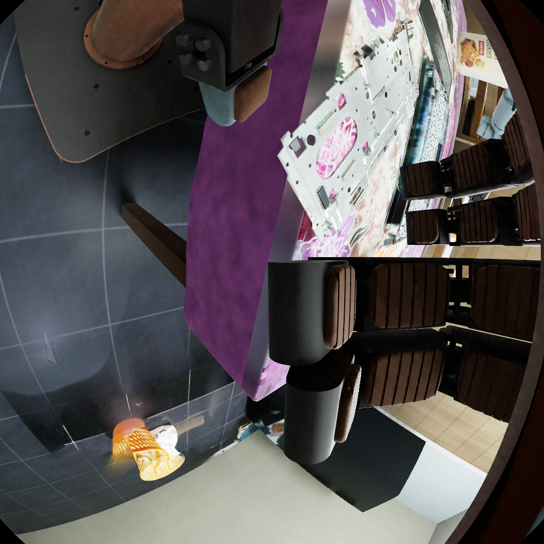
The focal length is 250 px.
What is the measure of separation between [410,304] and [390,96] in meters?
0.282

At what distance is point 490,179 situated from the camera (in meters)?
0.076

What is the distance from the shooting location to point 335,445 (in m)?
1.523

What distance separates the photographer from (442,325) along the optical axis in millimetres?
63

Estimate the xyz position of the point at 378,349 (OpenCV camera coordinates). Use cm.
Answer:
(3.0, 2.2, 6.4)

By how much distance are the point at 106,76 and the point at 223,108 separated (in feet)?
1.885

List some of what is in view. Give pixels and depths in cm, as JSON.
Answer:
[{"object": "orange container", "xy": [158, 456], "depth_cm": 109.9}]

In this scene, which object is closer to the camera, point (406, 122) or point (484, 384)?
point (484, 384)

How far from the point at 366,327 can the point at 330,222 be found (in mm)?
180

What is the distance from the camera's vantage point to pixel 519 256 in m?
1.060

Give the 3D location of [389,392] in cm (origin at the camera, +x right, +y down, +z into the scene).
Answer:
(3.4, 3.5, 6.2)

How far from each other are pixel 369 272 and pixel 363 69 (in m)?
0.219

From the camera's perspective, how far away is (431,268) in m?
0.060

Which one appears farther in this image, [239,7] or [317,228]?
[317,228]

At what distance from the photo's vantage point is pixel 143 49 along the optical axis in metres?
0.318

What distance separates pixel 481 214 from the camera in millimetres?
83

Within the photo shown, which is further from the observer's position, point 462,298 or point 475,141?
point 475,141

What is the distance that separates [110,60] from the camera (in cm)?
32.7
